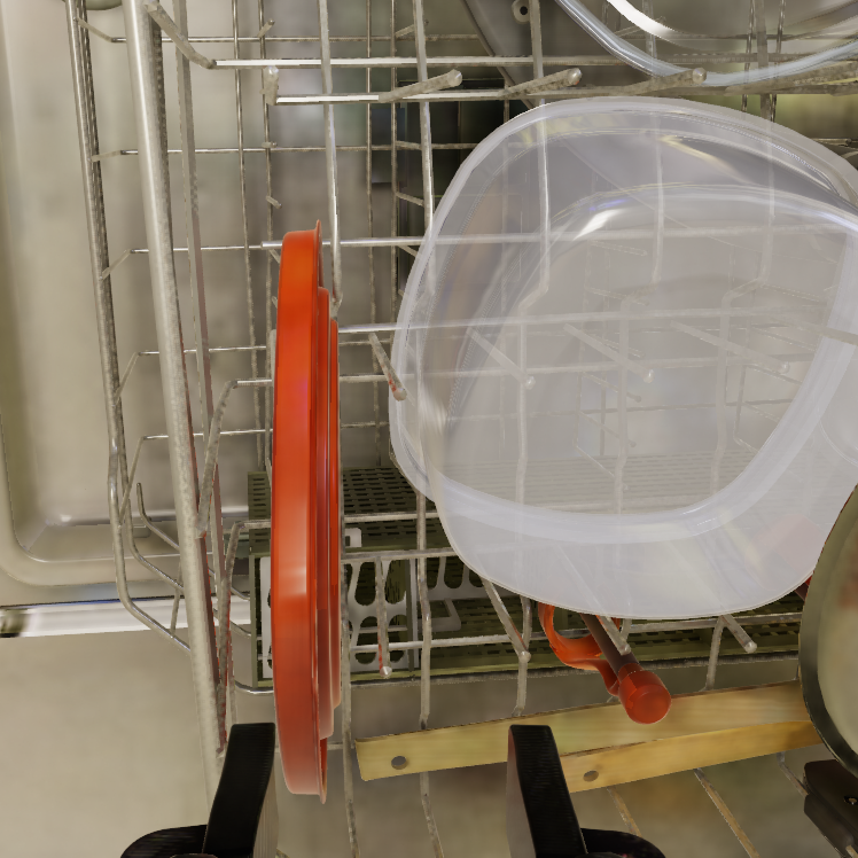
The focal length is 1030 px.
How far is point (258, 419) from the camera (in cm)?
69.8
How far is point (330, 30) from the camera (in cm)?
68.9
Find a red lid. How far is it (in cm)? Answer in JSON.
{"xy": [295, 408], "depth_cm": 25.5}
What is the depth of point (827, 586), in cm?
33.9
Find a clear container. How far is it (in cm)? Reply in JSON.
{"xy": [556, 318], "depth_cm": 29.4}
